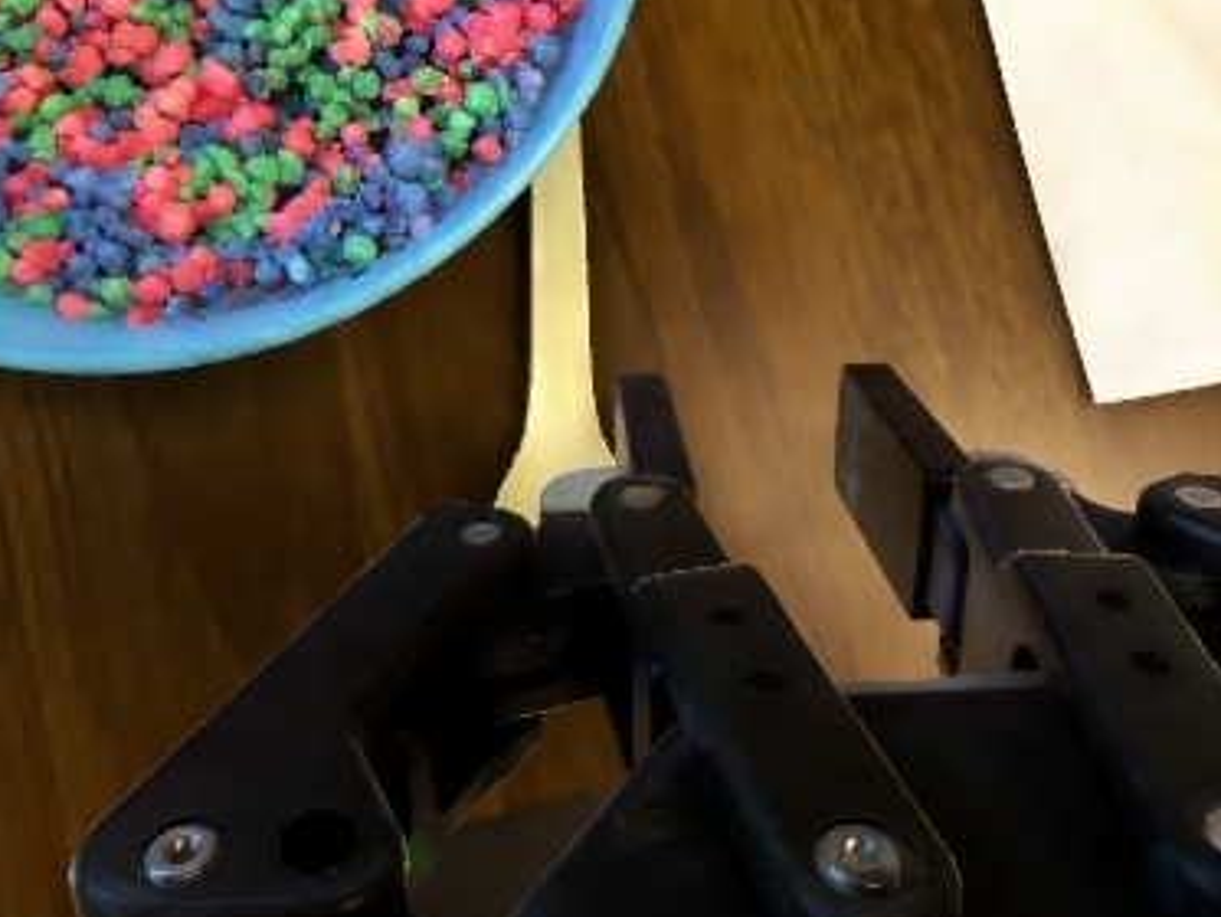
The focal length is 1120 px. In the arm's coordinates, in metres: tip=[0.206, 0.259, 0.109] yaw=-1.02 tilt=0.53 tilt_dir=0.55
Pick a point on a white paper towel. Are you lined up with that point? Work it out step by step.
White paper towel: pixel (1180, 63)
Going straight down, the gripper lands at: (691, 455)
Offset right in the picture ~ 0.115 m
Offset up in the picture ~ 0.083 m
Picture right, in the arm's axes = (cos(yaw), sin(yaw)) = (cos(-1.02), sin(-1.02)) = (0.523, -0.852)
Picture up, in the arm's axes = (-sin(yaw), cos(yaw)) = (0.852, 0.523)
Move = offset right * picture right + offset up * picture up = 0.115 * (0.523, -0.852) + 0.083 * (0.852, 0.523) = (0.131, -0.055) m
Goal = tip + move = (0.206, 0.259) + (0.131, -0.055) = (0.337, 0.204) m
Length of the move = sqrt(0.131**2 + (-0.055)**2) = 0.142 m
Lined up (within 0.02 m)? 0.142 >= 0.02, so no
